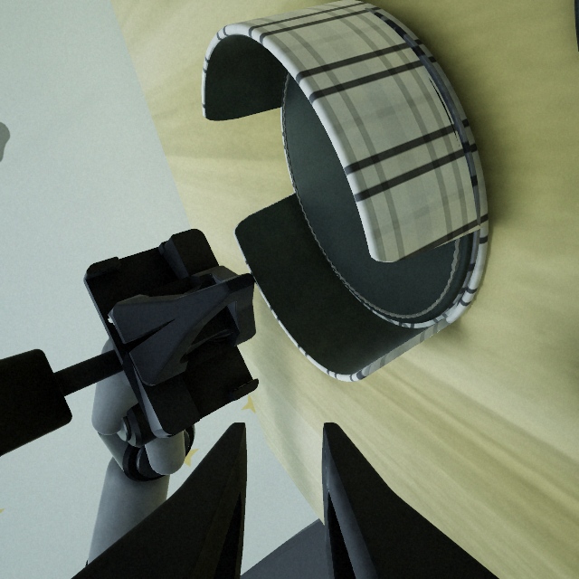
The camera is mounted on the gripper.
Of the plaid coaster box located at column 334, row 50 and the point at column 471, row 300, the camera is closer to the plaid coaster box located at column 334, row 50.
The camera sees the point at column 283, row 68 at a depth of 182 millimetres.
Of the point at column 487, row 507 and the point at column 292, row 387, the lower depth value goes to the point at column 487, row 507.
